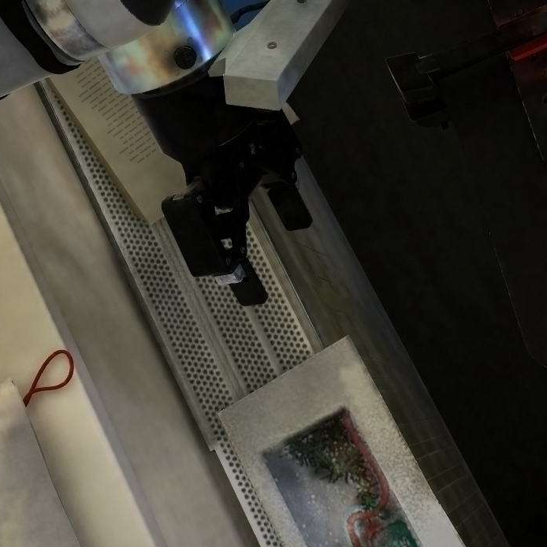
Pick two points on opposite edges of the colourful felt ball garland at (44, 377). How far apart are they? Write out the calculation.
True size ≈ 1.7 cm
Opposite edges: (38, 371), (56, 389)
Apparent size = √((56 - 38)² + (389 - 371)²) = 25 px
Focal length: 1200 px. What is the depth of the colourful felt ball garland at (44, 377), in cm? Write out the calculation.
Distance from the camera = focal length × true size / apparent size = 1200 × 1.7 / 25 = 81.6 cm
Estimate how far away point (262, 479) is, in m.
0.92
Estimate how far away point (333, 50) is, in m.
1.50
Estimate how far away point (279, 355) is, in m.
0.93
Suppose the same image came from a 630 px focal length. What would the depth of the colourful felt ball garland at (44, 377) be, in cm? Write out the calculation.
Distance from the camera = focal length × true size / apparent size = 630 × 1.7 / 25 = 42.8 cm
